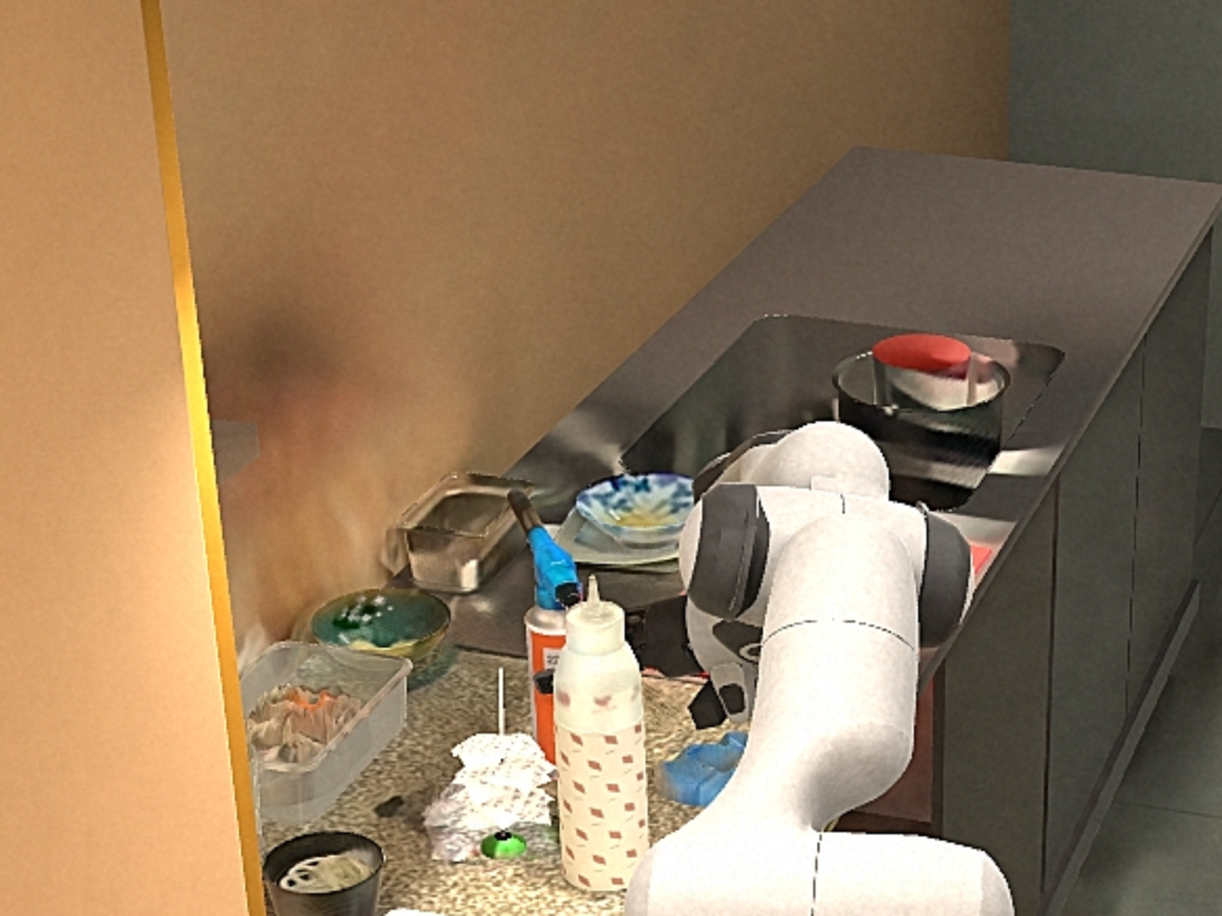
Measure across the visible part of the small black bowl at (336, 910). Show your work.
True size: about 10.2 cm
Edge pixels: (266, 882), (380, 882)
Size in pixels = 380 - 266 = 114 px
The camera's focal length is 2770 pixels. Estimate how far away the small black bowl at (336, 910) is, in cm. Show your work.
Depth = focal length * true size / size in pixels = 2770 * 10.2 / 114 = 247.8 cm
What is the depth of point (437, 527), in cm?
307.6
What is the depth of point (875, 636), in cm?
189.2
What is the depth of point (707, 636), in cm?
251.6
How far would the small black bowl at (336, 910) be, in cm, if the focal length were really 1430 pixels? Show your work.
Depth = focal length * true size / size in pixels = 1430 * 10.2 / 114 = 127.9 cm
